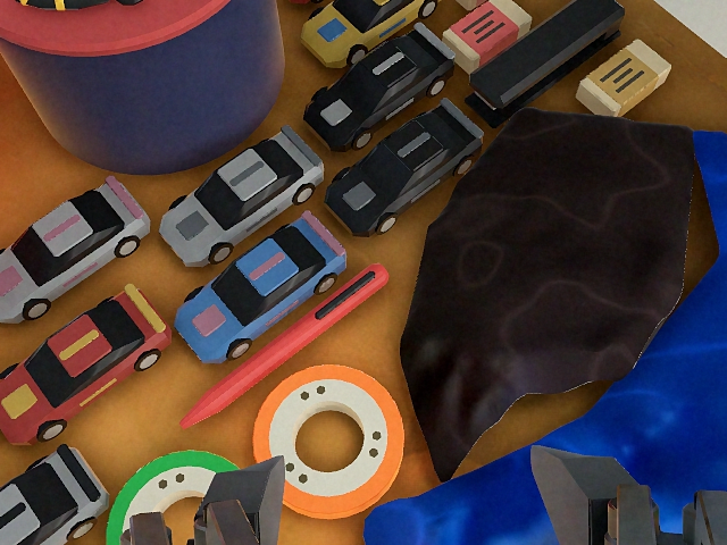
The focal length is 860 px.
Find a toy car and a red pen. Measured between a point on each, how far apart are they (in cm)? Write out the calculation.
Toy car: at (90, 237), depth ≈ 32.6 cm
Red pen: at (276, 350), depth ≈ 31.6 cm
Gap across the image ≈ 8.2 cm
Depth gap = 32.6 - 31.6 = 1.0 cm
Total distance = √(gap across the image² + depth gap²) = √(8.2² + 1.0²) = 8.3 cm
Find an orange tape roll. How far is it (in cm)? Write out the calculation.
Location: (276, 418)
Edge pixels: (289, 377), (372, 504)
Size in the image = √((372 - 289)² + (504 - 377)²) = 152 px
Real size ≈ 5.3 cm
Depth = focal length × real size / size in the image = 860 × 5.3 / 152 = 30.0 cm
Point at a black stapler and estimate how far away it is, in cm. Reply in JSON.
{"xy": [585, 23], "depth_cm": 36.3}
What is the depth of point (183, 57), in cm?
30.0
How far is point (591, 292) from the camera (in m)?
0.30
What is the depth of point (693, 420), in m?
0.29
